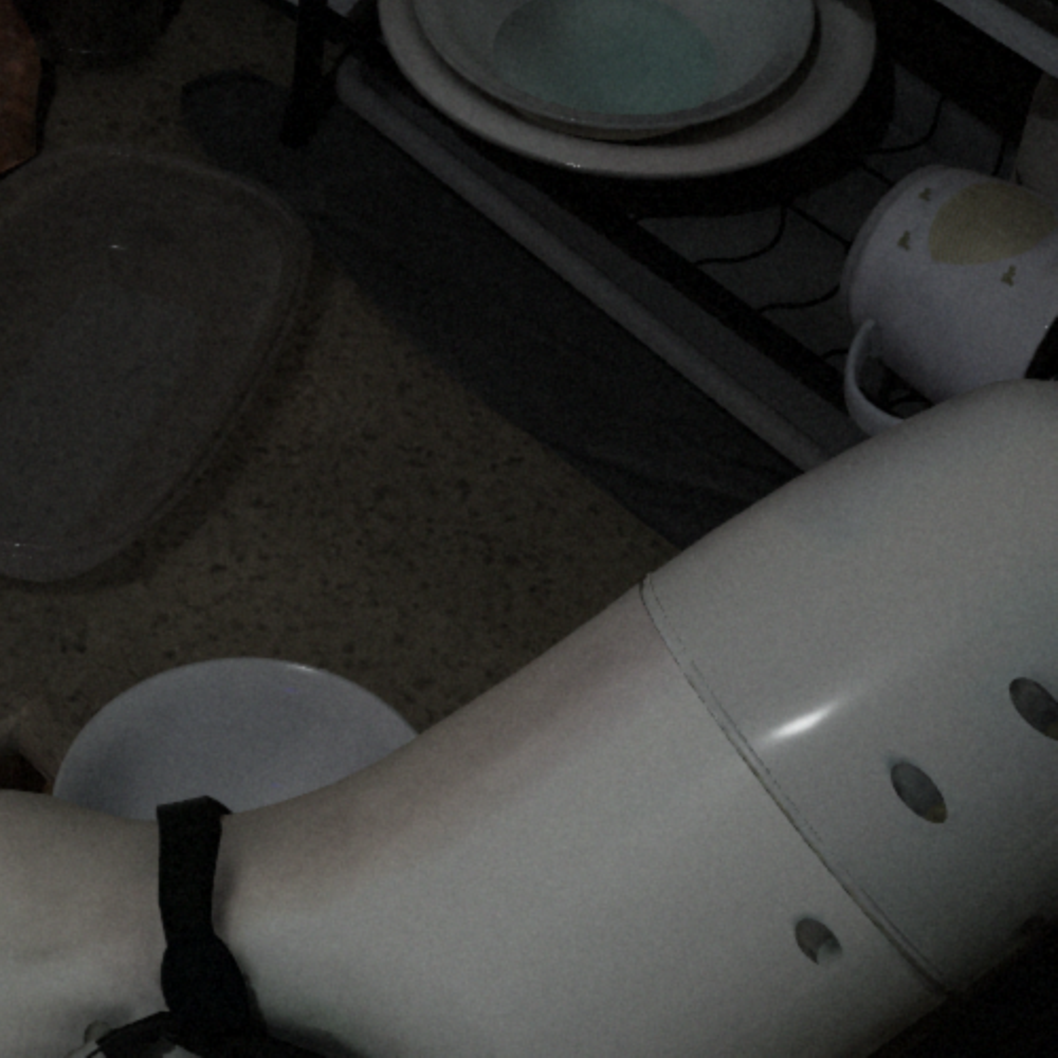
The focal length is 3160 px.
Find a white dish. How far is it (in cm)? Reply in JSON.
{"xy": [652, 34], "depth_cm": 148.6}
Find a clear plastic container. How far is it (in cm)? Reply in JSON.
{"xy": [92, 422], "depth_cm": 138.8}
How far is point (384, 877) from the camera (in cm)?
65.4
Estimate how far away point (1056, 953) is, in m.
1.297
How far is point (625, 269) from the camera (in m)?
1.436
